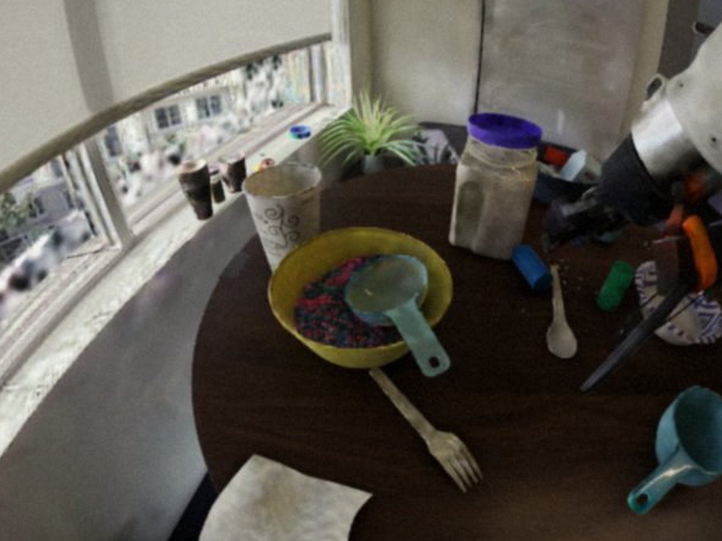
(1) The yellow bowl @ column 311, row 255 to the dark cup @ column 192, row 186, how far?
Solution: 613 mm
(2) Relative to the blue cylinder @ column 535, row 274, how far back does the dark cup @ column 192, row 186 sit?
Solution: 448 mm
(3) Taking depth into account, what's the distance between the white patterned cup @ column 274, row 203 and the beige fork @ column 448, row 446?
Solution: 282 mm
